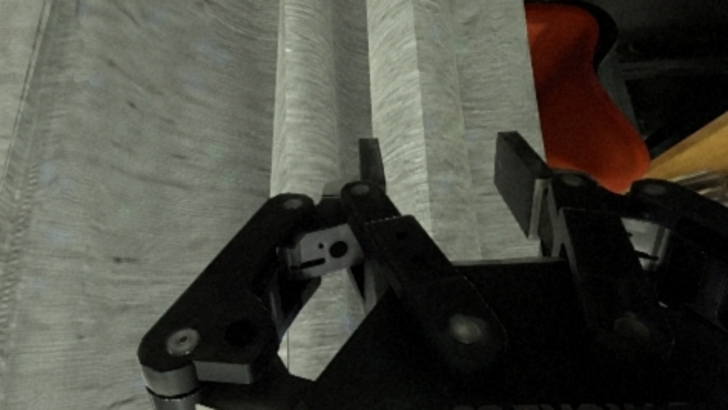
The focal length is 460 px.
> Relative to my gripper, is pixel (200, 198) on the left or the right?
I'd say left.
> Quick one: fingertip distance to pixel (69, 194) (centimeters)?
approx 18.9 centimeters
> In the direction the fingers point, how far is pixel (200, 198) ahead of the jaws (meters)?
Around 0.119 meters forward.
